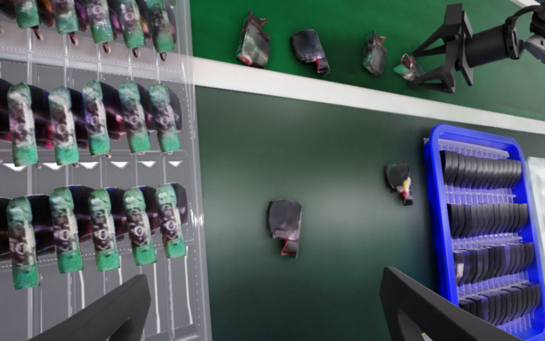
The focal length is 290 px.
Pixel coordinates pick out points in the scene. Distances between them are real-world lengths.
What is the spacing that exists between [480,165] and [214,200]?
555 millimetres

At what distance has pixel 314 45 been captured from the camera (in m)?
0.47

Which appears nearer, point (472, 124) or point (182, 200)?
point (182, 200)

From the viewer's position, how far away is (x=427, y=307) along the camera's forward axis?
0.08m

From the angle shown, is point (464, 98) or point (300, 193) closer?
point (300, 193)

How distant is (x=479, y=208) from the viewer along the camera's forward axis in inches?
22.29

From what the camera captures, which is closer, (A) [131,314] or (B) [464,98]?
(A) [131,314]

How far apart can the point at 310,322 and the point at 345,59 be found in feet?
1.45

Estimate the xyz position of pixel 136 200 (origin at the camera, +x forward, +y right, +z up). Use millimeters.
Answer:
(283, -135, -29)

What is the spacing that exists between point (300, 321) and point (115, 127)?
341 mm

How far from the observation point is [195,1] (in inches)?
15.78

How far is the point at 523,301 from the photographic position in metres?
0.59

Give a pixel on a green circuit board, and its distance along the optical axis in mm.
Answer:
(38, 224), 254 mm

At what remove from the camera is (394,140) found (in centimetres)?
54.5

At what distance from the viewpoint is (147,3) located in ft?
1.05

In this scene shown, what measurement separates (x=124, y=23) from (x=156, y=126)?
0.11m

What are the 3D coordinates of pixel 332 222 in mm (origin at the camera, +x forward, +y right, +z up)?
(449, 95, -82)

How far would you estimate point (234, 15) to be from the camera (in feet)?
1.40
